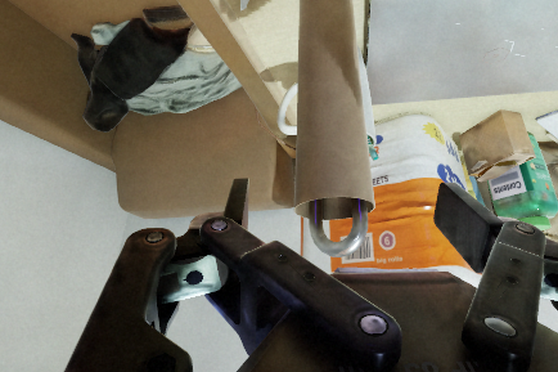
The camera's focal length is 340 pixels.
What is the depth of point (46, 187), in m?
0.958
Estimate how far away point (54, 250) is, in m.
0.954
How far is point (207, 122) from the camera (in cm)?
100.6
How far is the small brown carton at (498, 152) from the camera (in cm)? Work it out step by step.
Real size ~ 10.7 cm
Opposite edges: (482, 119), (507, 171)
Apparent size = sqrt((507 - 482)**2 + (171 - 119)**2) = 58 px
Depth = focal length * real size / apparent size = 340 * 10.7 / 58 = 62.7 cm
